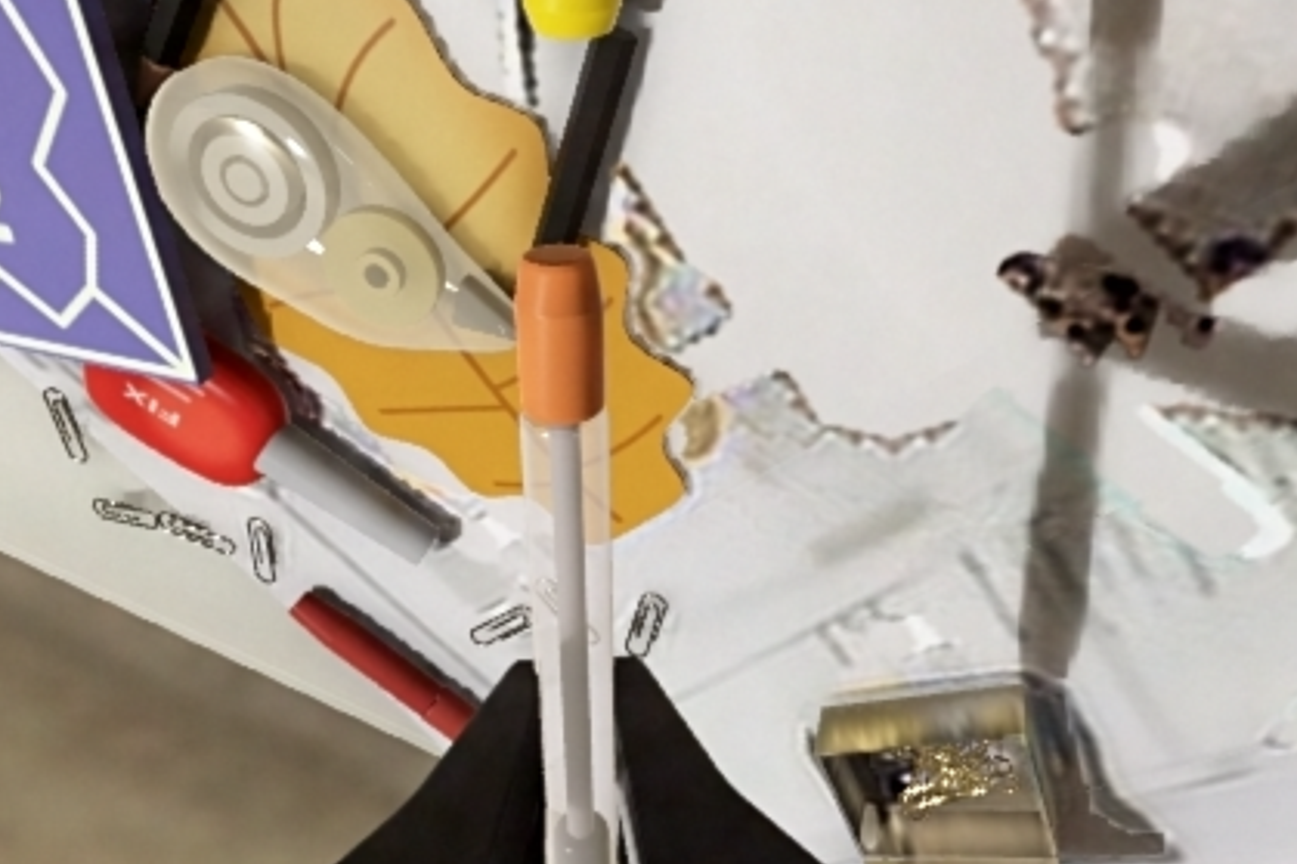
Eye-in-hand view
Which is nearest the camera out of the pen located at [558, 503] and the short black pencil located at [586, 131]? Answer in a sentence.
Of the pen located at [558, 503] and the short black pencil located at [586, 131], the one in front from the camera's view is the pen.
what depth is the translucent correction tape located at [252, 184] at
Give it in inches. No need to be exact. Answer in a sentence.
The translucent correction tape located at [252, 184] has a depth from the camera of 8 in.
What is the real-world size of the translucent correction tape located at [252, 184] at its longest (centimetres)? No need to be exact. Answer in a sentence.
Measured end to end, the translucent correction tape located at [252, 184] is approximately 7 cm.
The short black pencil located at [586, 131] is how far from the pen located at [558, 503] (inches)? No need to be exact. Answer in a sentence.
Taking depth into account, the pen located at [558, 503] and the short black pencil located at [586, 131] are 4 in apart.
